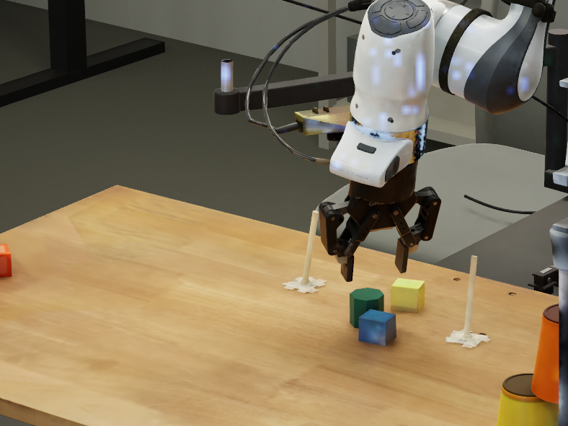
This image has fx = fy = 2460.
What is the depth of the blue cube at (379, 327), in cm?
291.3
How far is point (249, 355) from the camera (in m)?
2.794
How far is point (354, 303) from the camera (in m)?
2.860
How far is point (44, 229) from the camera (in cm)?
316.6
